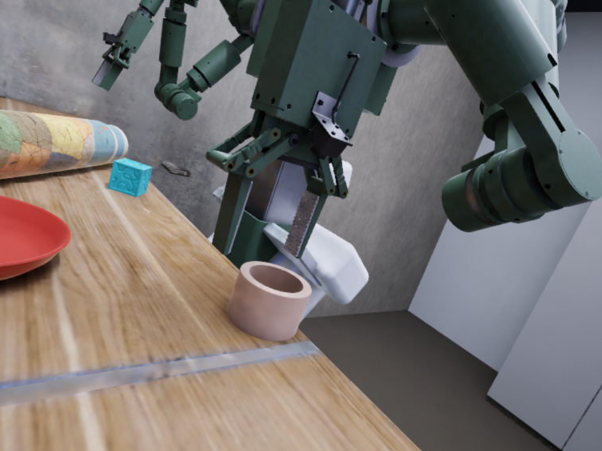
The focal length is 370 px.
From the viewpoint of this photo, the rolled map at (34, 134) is 20.5 inches away.
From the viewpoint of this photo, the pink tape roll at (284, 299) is 14.1 inches away.
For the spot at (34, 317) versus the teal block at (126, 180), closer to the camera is the spot at (34, 317).
